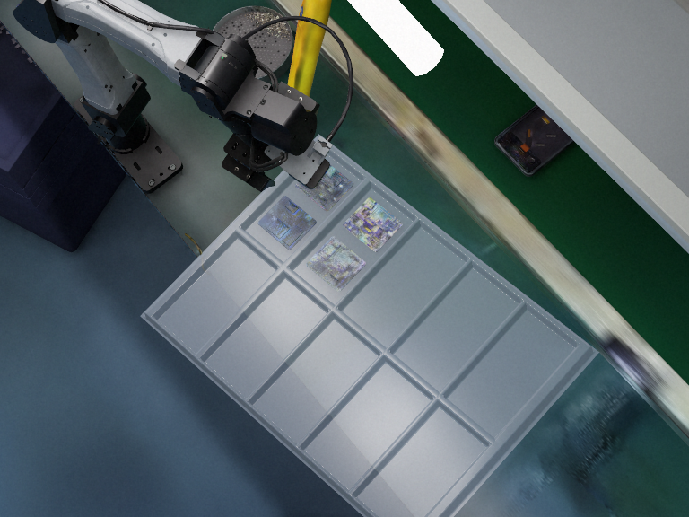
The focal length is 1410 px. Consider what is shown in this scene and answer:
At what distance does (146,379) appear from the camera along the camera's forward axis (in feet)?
9.307

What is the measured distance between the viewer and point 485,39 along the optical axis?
1.529 metres

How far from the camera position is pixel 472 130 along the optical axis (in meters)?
2.047

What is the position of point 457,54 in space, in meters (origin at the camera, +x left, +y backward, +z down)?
(-0.168, -2.099, -0.303)

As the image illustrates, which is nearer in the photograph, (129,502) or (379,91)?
(379,91)

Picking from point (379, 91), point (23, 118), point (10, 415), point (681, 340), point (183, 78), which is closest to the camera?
point (183, 78)

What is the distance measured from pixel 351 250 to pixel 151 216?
1081mm

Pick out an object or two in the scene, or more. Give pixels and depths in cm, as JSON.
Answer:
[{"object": "compartment tray", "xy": [375, 348], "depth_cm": 191.1}, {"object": "circuit board", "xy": [325, 261], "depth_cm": 198.1}, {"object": "pale rail", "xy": [472, 179], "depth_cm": 200.5}]

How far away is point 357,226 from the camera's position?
1.996 m

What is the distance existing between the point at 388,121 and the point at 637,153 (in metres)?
0.658

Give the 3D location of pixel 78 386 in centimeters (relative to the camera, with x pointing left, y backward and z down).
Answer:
(53.8, -284.9, 25.9)

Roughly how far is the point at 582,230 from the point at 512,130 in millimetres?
182

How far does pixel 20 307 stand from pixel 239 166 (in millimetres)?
1250

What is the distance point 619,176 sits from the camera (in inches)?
57.53

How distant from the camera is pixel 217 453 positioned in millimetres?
2759

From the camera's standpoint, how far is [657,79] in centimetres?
148.2

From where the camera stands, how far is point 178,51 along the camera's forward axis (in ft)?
5.391

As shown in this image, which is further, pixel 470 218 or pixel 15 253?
pixel 15 253
